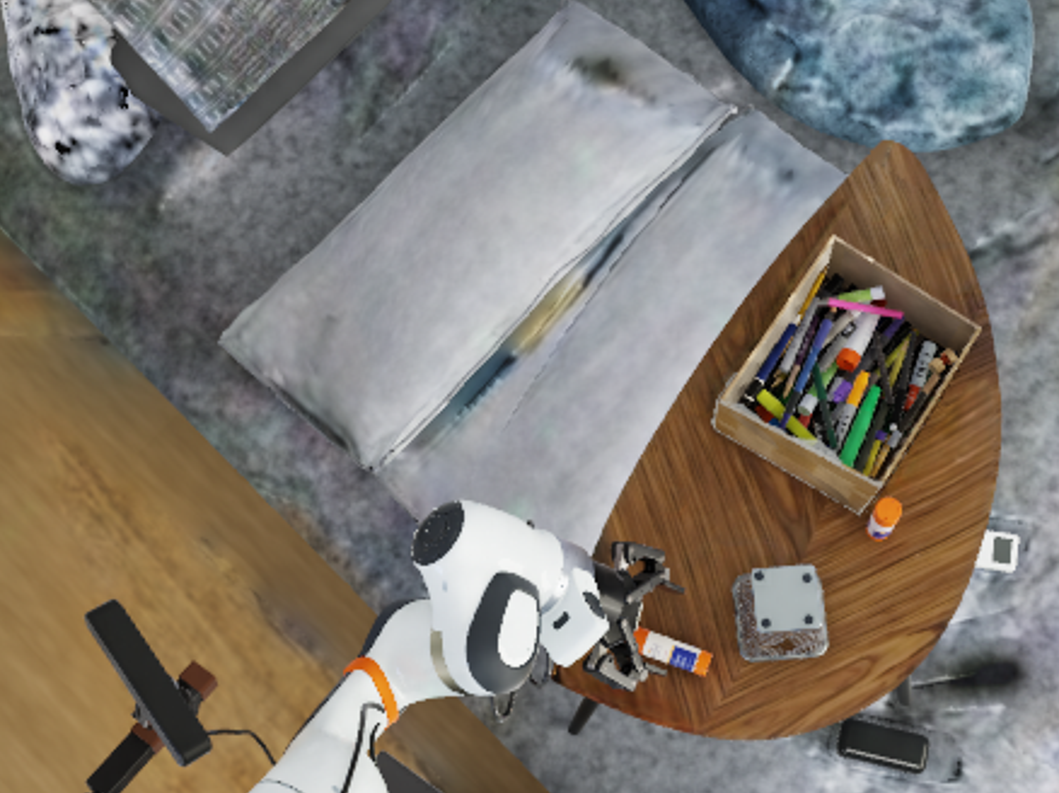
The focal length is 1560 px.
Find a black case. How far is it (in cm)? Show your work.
Pixel: (893, 743)
Opposite edges: (836, 735), (927, 756)
Size in pixels = √((927 - 836)² + (756 - 735)²) = 93 px
Actual size ≈ 12.6 cm
Distance = focal length · actual size / size in pixels = 1560 · 12.6 / 93 = 211.4 cm
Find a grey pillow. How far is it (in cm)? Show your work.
Pixel: (402, 259)
Opposite edges: (292, 409), (651, 50)
Size in pixels = √((651 - 292)² + (409 - 50)²) = 508 px
Actual size ≈ 76.2 cm
Distance = focal length · actual size / size in pixels = 1560 · 76.2 / 508 = 234.0 cm
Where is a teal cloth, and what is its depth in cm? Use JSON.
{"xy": [958, 37], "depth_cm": 240.0}
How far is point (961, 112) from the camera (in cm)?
238.6
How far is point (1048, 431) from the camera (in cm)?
229.3
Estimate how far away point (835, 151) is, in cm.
243.5
